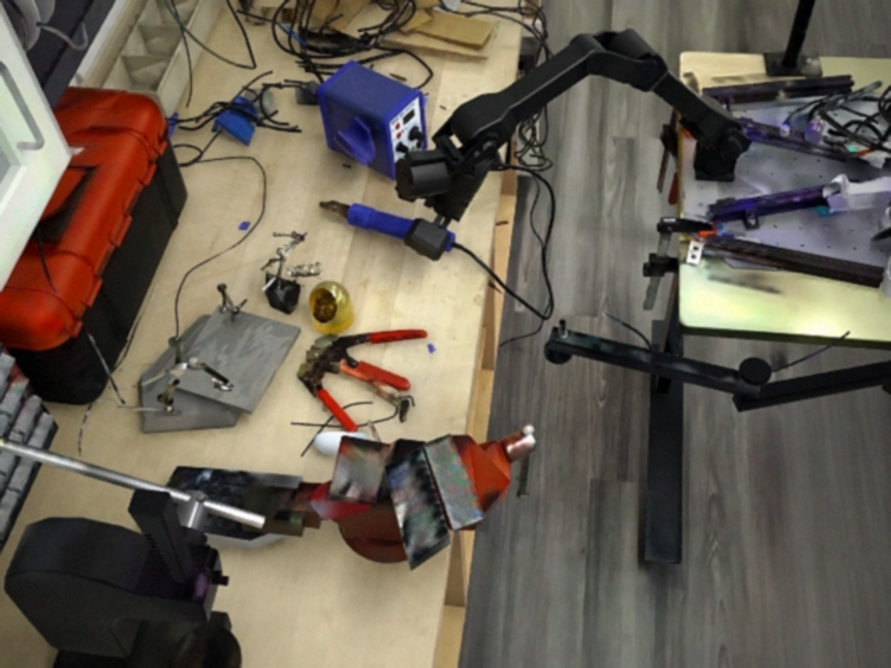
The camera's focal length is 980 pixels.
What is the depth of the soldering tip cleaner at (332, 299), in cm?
154.5
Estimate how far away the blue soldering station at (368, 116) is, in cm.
167.3
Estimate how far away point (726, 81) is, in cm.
183.0
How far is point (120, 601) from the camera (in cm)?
98.7
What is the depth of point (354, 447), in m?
1.208
